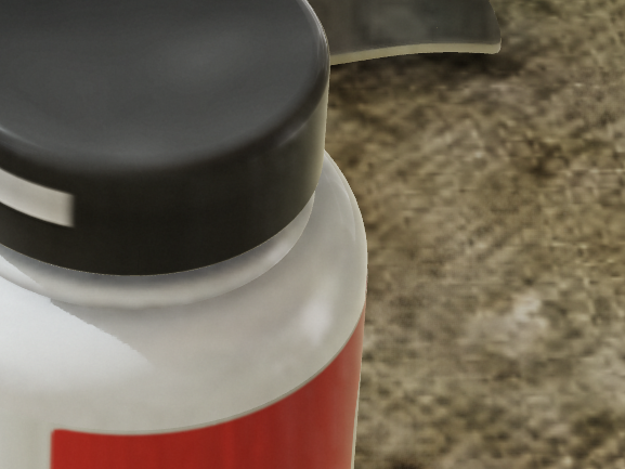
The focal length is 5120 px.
pixel (25, 303) vs the metal spoon seen at (381, 10) nearer: Pixel (25, 303)
more distant: pixel (500, 295) or pixel (297, 305): Pixel (500, 295)
depth reading for pixel (426, 428): 62.6 cm
camera-nearest of pixel (541, 28) and pixel (195, 29): Pixel (195, 29)
true distance pixel (297, 305) to the metal spoon seen at (381, 10): 16.7 cm
Distance (pixel (195, 29), pixel (25, 303)): 3.2 cm
pixel (295, 199) distance to camera: 51.1 cm
